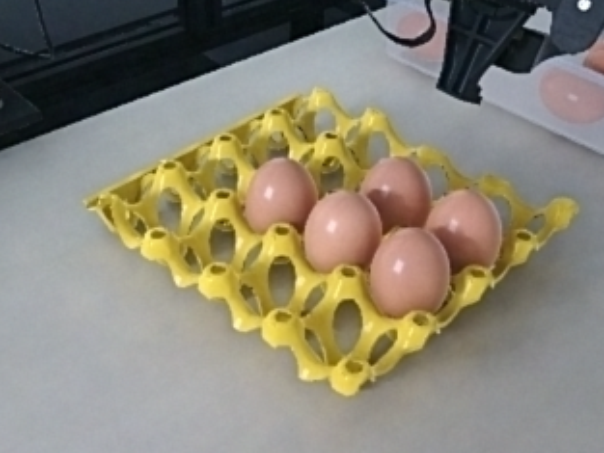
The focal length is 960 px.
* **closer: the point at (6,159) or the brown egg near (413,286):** The brown egg near (413,286).
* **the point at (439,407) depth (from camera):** 50.2 cm.
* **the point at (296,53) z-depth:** 81.8 cm.
